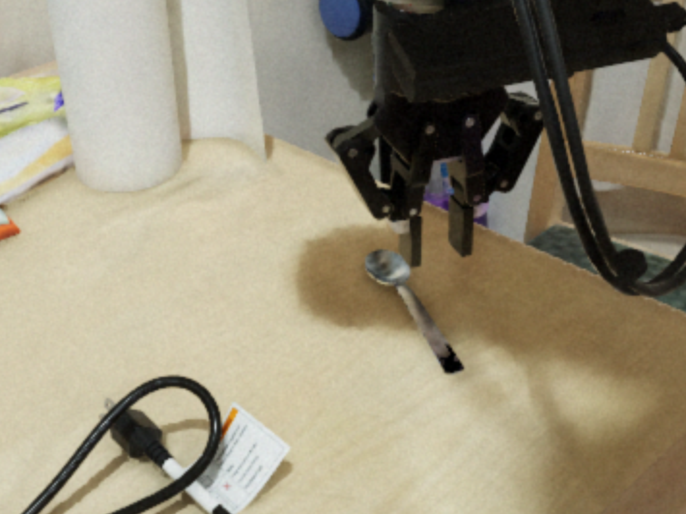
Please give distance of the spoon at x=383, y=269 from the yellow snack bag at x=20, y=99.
41.1 centimetres

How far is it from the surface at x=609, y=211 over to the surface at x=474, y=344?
92.0 centimetres

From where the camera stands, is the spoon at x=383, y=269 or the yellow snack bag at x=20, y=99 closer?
The spoon

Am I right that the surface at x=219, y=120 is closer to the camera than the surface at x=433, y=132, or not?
Nope

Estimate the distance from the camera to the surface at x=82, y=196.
82.5 centimetres

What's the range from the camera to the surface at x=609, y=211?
150.2 centimetres

